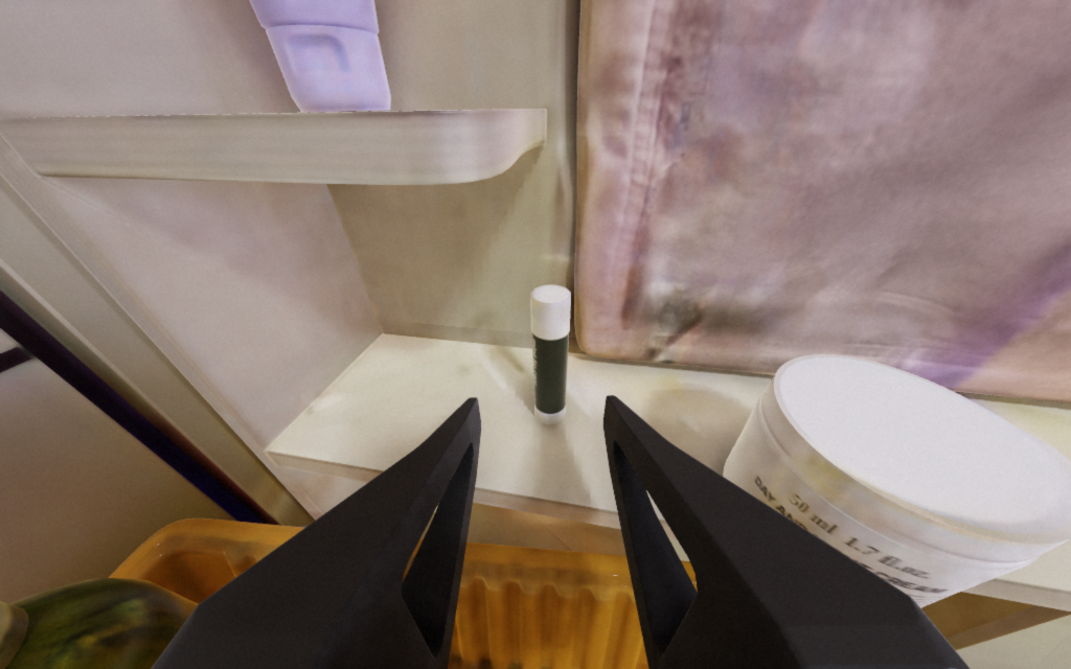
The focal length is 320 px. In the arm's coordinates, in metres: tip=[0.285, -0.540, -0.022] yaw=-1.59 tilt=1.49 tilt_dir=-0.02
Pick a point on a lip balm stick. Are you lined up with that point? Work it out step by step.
Lip balm stick: at (550, 353)
Spot straight below the gripper: (542, 473)
Offset right in the picture ≈ 0.005 m
Offset up in the picture ≈ 0.024 m
Picture right, in the arm's axes = (cos(yaw), sin(yaw)) = (cos(-1.59), sin(-1.59)) = (-0.019, -1.000)
Picture up, in the arm's axes = (-sin(yaw), cos(yaw)) = (1.000, -0.019)
Move = offset right * picture right + offset up * picture up = 0.005 * (-0.019, -1.000) + 0.024 * (1.000, -0.019) = (0.024, -0.005) m
New position = tip + move = (0.285, -0.540) + (0.024, -0.005) = (0.309, -0.545) m
Distance to move = sqrt(0.024^2 + (-0.005)^2) = 0.025 m
Lined up (within 0.02 m)? 0.025 >= 0.02, so no
